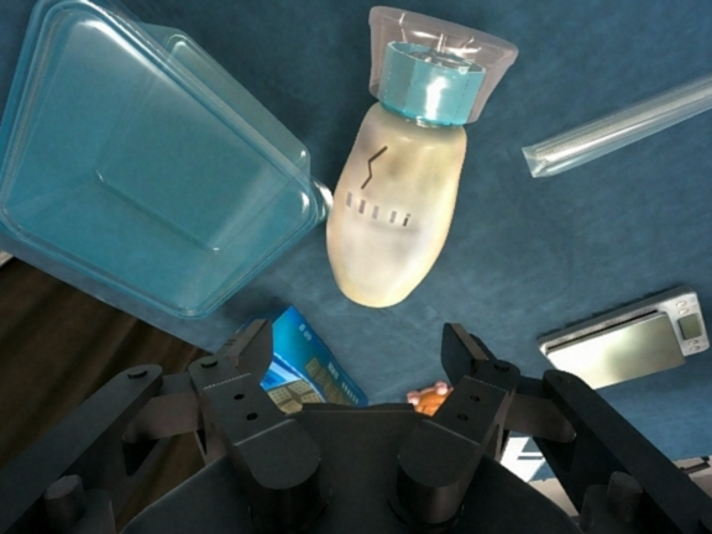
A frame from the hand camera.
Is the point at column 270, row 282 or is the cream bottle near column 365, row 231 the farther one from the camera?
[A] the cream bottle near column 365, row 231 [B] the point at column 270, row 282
[B] the point at column 270, row 282
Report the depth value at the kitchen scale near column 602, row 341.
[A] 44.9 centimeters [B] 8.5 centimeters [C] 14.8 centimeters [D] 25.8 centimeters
[D] 25.8 centimeters
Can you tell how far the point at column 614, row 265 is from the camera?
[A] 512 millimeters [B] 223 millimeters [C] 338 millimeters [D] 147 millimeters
[B] 223 millimeters
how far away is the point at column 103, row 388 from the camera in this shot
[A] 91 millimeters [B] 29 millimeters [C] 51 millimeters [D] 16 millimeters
[A] 91 millimeters
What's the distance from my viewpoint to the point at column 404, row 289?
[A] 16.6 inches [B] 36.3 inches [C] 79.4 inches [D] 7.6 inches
[D] 7.6 inches
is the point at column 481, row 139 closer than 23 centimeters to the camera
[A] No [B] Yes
[B] Yes
